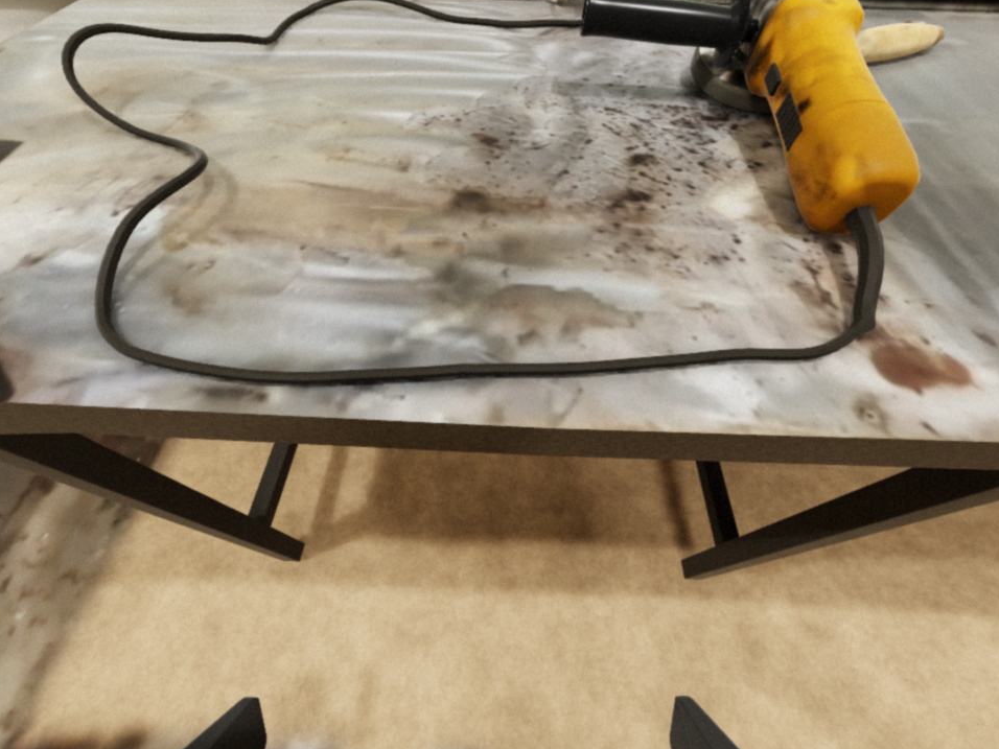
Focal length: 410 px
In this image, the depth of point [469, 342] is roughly 248 millimeters.
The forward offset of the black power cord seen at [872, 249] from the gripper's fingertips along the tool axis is 209 millimeters.
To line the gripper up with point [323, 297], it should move 109 millimeters left and 75 millimeters up.
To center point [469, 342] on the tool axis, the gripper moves 12 millimeters left and 50 millimeters up.
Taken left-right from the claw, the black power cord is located 248 millimeters right.
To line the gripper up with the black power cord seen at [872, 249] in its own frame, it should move 248 millimeters right and 105 millimeters up.
